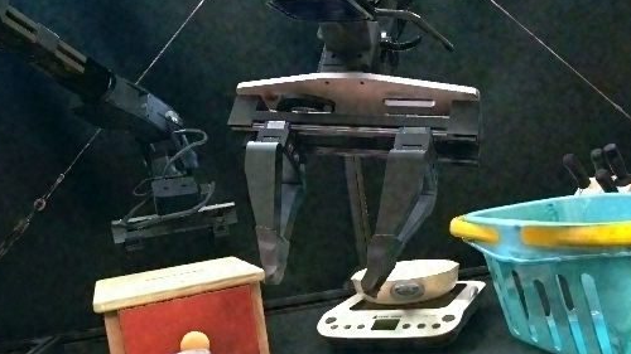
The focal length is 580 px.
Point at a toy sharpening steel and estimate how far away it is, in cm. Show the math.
Location: (624, 177)
Edges: (607, 145), (627, 185)
Size in pixels = √((627 - 607)² + (185 - 145)²) = 45 px
Actual size ≈ 5.8 cm
Depth = focal length · actual size / size in pixels = 580 · 5.8 / 45 = 74.8 cm
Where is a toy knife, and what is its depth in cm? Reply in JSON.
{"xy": [584, 182], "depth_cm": 75.7}
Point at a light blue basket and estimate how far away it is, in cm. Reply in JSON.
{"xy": [605, 260], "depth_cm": 41.4}
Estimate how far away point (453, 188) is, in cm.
86.9
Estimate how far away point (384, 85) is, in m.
0.327
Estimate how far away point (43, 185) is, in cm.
79.2
